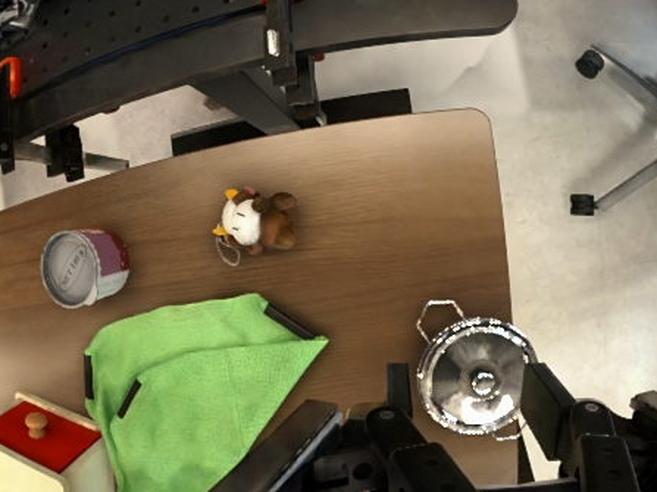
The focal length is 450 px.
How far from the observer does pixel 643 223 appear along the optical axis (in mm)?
973

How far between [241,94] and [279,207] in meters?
0.364

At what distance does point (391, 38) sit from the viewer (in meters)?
0.308

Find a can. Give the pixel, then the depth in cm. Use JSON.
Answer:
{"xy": [103, 251], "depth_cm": 34.6}

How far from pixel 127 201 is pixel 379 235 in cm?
23.0

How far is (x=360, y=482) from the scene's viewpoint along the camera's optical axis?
0.354 ft

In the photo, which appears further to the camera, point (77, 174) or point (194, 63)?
point (77, 174)

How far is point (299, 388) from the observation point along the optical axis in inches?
14.85

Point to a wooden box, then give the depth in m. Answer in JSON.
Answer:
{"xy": [38, 447], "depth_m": 0.338}

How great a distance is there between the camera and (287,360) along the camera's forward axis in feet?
1.203

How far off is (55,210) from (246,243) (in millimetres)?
222

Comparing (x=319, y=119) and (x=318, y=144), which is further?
(x=319, y=119)

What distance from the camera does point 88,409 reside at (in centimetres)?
39.7

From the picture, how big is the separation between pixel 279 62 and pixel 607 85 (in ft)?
3.515

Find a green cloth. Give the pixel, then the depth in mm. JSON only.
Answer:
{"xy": [182, 379], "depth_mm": 385}

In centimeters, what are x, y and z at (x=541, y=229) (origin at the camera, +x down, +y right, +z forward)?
(-4.7, 52.1, 101.1)

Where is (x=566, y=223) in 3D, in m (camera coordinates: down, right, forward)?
(-0.065, 0.589, 1.002)

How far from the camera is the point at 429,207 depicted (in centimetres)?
35.3

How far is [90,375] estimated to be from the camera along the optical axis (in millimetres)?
391

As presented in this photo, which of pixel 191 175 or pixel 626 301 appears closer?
pixel 191 175
